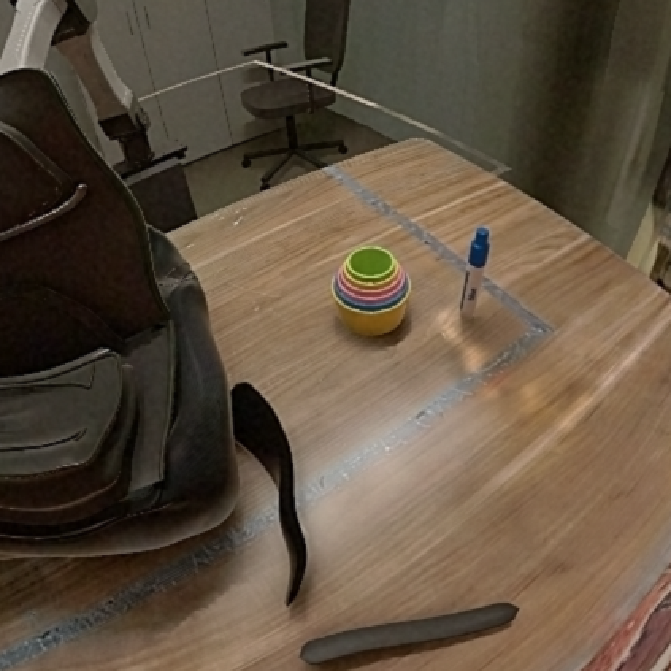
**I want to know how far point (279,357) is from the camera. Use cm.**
47.2 centimeters

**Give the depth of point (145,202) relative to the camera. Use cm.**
81.7 centimeters

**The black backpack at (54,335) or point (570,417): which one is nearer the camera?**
the black backpack at (54,335)

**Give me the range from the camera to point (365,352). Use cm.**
46.8 centimeters

